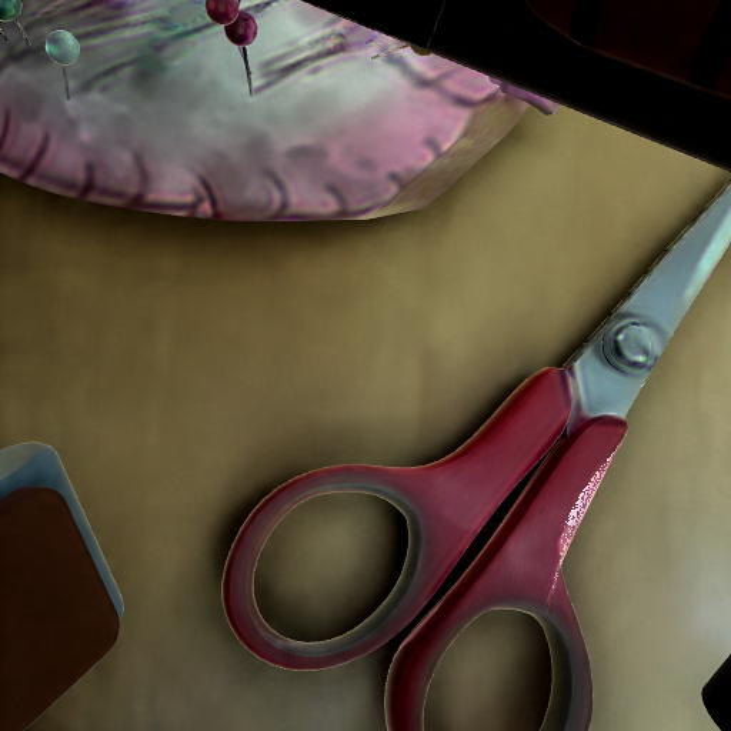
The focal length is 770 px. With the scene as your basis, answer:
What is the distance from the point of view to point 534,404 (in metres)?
0.12

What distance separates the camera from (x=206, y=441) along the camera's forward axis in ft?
0.40

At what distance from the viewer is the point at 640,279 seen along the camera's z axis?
5.22 inches

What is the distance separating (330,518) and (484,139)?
2.60 inches

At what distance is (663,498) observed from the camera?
0.13 m

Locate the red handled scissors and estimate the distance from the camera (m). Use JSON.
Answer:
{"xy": [558, 399], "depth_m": 0.122}

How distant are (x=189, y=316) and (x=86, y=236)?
21 mm

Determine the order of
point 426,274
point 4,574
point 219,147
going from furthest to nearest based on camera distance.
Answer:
point 426,274 > point 219,147 > point 4,574

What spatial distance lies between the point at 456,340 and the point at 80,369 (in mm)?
61

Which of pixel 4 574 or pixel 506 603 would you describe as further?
pixel 506 603

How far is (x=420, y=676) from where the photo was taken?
0.11 metres

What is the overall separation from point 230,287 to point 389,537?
0.05 m

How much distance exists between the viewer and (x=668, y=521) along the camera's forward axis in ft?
0.42

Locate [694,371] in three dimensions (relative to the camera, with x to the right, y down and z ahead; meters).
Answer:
(0.058, 0.001, 0.135)

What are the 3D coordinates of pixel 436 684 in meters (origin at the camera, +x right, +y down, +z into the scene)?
(0.011, 0.049, 0.119)

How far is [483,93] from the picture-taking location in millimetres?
121

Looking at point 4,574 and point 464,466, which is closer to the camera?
point 4,574

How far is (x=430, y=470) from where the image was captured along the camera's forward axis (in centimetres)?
11.7
